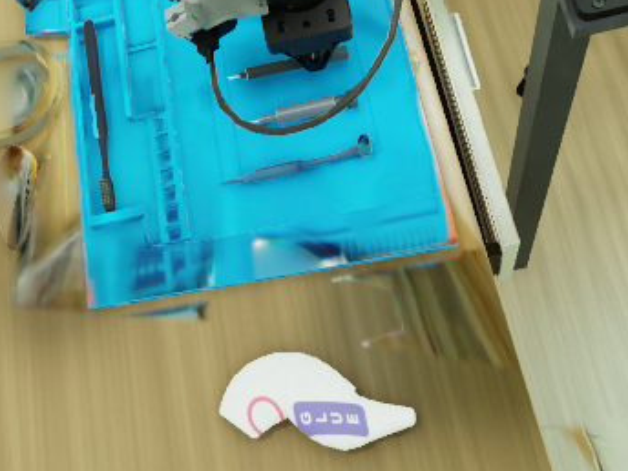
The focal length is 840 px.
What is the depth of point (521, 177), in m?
1.108
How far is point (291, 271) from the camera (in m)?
0.679
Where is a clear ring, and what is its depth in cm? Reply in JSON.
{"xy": [0, 106], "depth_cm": 78.3}
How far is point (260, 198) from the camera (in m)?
0.707
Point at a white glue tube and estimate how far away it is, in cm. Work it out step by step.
Pixel: (254, 400)
Endpoints: (226, 388), (407, 413)
Size in pixels = sqrt((407 - 226)**2 + (413 - 388)**2) = 183 px
Real size ~ 13.7 cm
Depth = focal length * real size / size in pixels = 840 * 13.7 / 183 = 62.9 cm
